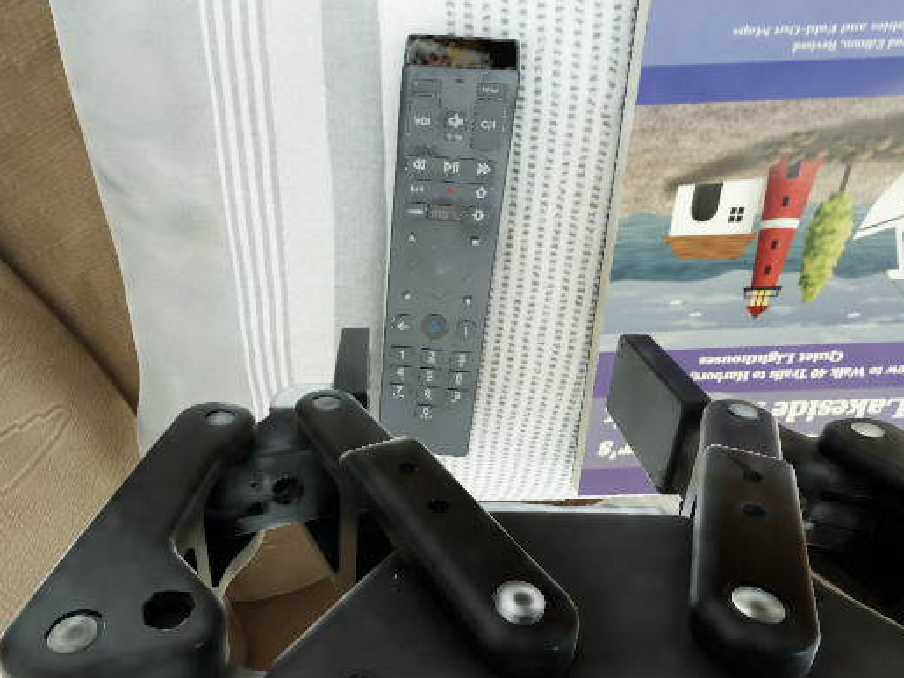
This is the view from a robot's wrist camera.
Input: Is the target, the spot at pixel column 397, row 336, left or right of where the fingers are?
Output: In the photo, the spot at pixel column 397, row 336 is found to the left of the gripper.
Input: How deep is the black remote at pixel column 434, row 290 relative to the fingertips, in the gripper's pointing direction? In inches, please.
Output: The axial distance from the jaws to the black remote is 4.5 inches.
Input: The spot at pixel column 397, row 336 — how far ahead of the fingertips along the approach axis? In inches, please.
Output: Ignoring sideways offset, the spot at pixel column 397, row 336 is ahead of the fingertips along the approach axis by 4.6 inches.
